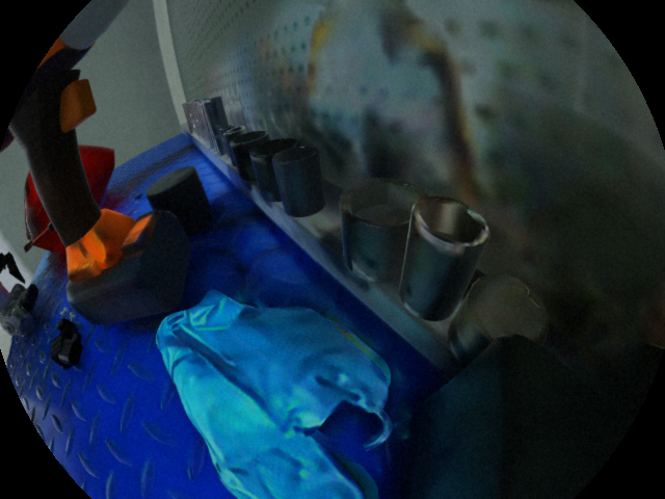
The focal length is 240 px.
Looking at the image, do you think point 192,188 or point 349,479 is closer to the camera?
point 349,479

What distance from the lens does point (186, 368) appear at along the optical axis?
0.097 metres

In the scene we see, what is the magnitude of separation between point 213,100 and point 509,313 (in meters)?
0.326

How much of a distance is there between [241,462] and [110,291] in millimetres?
128

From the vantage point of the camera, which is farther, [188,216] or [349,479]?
[188,216]

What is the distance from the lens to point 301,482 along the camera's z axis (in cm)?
6.4

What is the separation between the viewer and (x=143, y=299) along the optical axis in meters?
0.117

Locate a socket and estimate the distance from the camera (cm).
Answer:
(436, 276), 7.2 cm

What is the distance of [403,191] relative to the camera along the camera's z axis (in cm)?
10.8

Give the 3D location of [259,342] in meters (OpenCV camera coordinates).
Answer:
(-0.035, 0.044, 0.104)

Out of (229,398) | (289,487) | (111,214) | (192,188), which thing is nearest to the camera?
(289,487)

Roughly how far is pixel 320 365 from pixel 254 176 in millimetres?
154

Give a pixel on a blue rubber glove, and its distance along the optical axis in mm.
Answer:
(271, 439), 77 mm

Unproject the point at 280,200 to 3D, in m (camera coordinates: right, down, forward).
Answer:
(-0.037, -0.035, 0.164)

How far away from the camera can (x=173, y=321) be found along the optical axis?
119mm

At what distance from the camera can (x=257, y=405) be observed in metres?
0.087

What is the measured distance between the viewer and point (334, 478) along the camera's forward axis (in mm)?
67

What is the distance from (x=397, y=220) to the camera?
0.109 meters

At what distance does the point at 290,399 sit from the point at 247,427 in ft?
0.078
